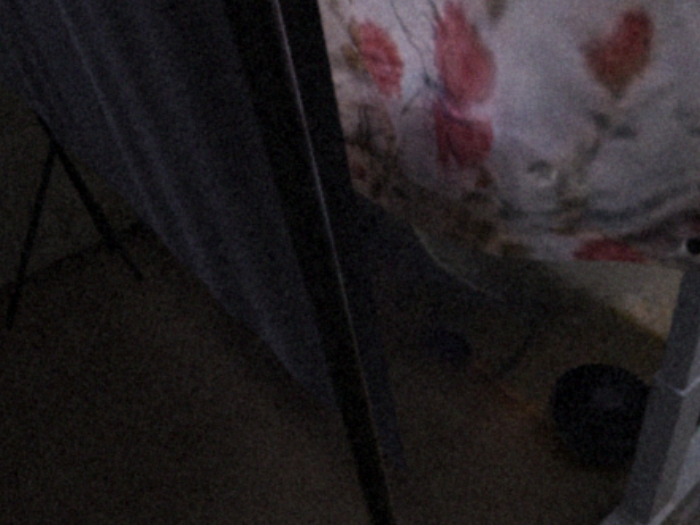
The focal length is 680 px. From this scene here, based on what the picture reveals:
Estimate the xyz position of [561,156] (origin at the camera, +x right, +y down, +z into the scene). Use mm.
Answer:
(131, -64, 402)

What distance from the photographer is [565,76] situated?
0.373m

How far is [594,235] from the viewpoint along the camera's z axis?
0.435 meters

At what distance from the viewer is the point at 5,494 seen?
1.393 metres

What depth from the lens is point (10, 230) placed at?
1834 mm

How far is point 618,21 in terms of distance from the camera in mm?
344

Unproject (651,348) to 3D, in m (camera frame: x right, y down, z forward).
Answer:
(0.655, 0.184, 1.373)

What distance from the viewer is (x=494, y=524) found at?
114.7 centimetres

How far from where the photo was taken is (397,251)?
175.3 cm

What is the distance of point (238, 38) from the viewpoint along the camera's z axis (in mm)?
309

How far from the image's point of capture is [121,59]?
65.7 cm

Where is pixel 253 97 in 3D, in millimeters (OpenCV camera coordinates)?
(-40, -75, 328)
